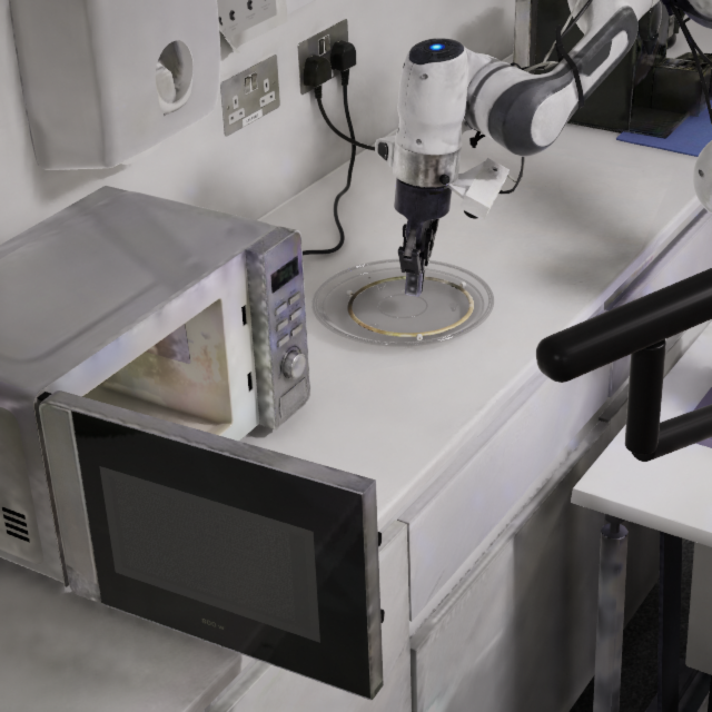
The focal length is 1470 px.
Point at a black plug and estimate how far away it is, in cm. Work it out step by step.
Position in the image: (347, 55)
Edges: (343, 40), (343, 85)
Apparent span = 85 - 40 = 45 px
Real span ≈ 7.5 cm
Depth = focal length * real span / apparent span = 1470 * 7.5 / 45 = 245.0 cm
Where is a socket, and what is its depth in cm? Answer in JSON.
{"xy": [309, 46], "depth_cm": 234.7}
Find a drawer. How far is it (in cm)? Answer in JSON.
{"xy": [566, 406], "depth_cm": 211.4}
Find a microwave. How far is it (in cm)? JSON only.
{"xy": [138, 433], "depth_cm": 136.7}
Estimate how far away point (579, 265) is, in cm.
217.3
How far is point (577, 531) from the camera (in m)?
2.27
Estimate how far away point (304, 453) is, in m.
1.77
